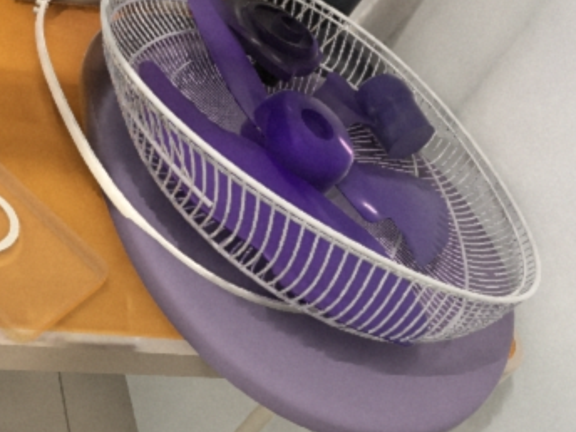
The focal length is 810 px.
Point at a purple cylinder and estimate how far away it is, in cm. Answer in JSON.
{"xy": [394, 113], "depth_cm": 76.6}
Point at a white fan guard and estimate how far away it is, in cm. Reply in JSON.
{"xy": [111, 49], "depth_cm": 55.2}
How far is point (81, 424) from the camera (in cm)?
129.8
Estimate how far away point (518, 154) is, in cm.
76.5
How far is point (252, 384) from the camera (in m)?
0.512
